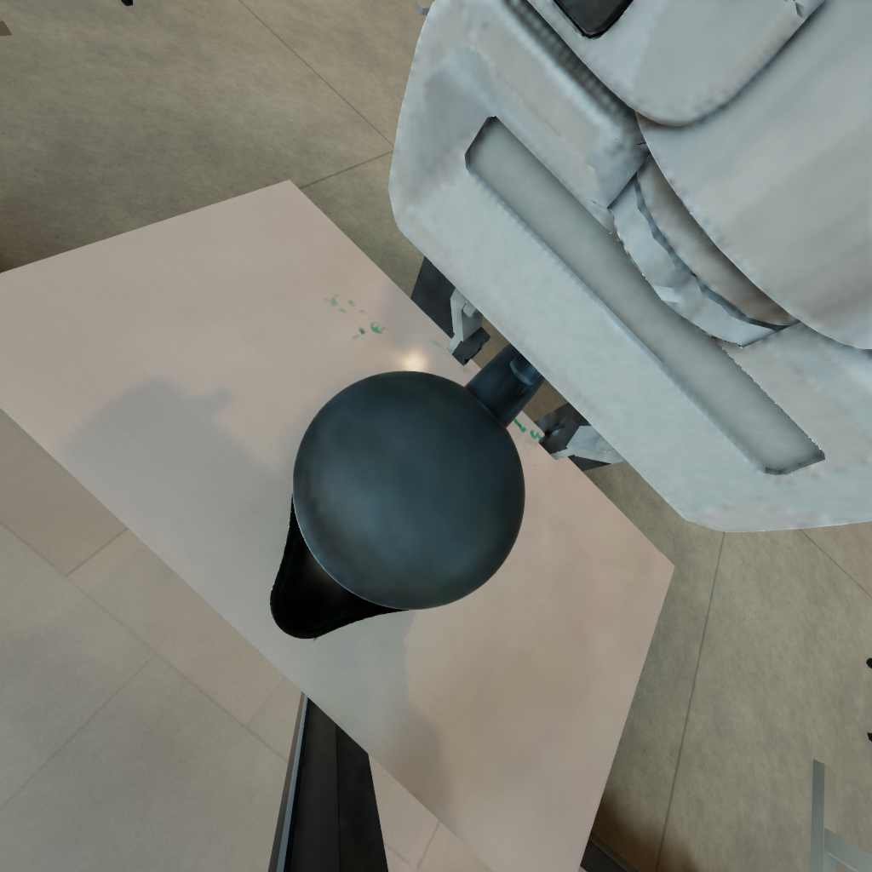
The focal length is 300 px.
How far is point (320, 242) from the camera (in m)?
0.414
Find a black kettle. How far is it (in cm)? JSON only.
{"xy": [450, 467], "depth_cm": 12.7}
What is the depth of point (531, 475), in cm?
40.9
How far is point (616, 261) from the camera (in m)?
0.089
